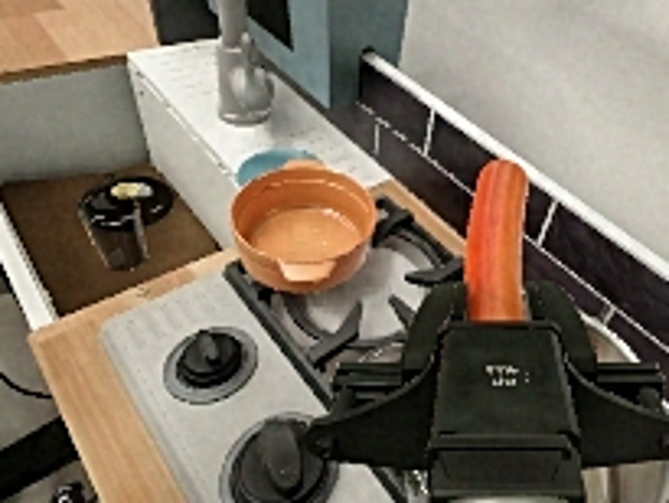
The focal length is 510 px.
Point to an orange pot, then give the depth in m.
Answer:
(282, 243), 0.380 m

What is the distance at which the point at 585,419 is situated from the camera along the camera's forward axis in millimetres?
125

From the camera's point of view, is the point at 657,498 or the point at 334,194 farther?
the point at 334,194

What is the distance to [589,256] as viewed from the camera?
0.314m

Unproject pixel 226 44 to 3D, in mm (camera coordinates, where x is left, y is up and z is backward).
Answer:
(82, 189, -487)

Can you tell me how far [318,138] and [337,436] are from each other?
1.346 ft

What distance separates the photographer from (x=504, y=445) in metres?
0.089

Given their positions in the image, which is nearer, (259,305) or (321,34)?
(259,305)

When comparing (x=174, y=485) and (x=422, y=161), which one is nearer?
(x=174, y=485)

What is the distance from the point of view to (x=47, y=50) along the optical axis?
62.1 cm

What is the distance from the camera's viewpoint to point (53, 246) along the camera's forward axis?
2.031 ft

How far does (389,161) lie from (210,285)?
189 millimetres

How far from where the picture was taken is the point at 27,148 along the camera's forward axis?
0.652 m

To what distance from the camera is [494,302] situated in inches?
7.22

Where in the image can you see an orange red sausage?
(484, 256)

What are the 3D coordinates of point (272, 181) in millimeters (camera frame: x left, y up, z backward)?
(32, 52, -382)

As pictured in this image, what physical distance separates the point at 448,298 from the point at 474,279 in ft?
0.086

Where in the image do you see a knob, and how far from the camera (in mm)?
(275, 468), 280 mm

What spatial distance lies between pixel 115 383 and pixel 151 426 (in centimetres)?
4.2

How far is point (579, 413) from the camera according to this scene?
0.125 metres
